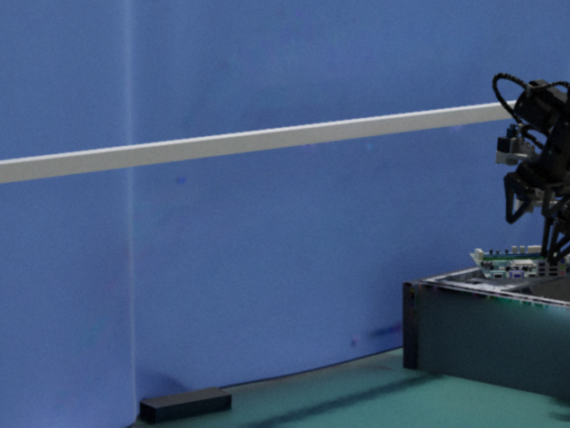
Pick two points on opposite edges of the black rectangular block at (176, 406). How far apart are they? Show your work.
Physical size: about 15.8 cm
Edge pixels: (139, 413), (231, 396)
Apparent size = sqrt((231 - 139)^2 + (413 - 396)^2) = 94 px
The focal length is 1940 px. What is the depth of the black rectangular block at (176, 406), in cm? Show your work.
Depth = focal length * physical size / apparent size = 1940 * 15.8 / 94 = 326.1 cm
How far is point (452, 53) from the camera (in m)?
3.76
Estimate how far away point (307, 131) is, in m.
3.22
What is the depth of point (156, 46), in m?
3.16
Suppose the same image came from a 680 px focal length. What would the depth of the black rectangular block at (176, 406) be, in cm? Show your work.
Depth = focal length * physical size / apparent size = 680 * 15.8 / 94 = 114.3 cm
